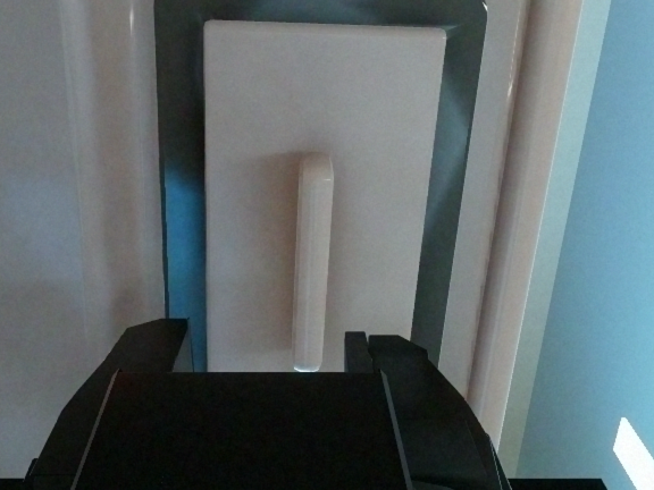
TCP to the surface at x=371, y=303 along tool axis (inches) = 1
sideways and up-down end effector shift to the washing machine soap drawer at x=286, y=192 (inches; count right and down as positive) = +0, -1
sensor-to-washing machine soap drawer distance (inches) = 6
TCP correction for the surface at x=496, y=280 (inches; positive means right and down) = +2, +0
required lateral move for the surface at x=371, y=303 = right
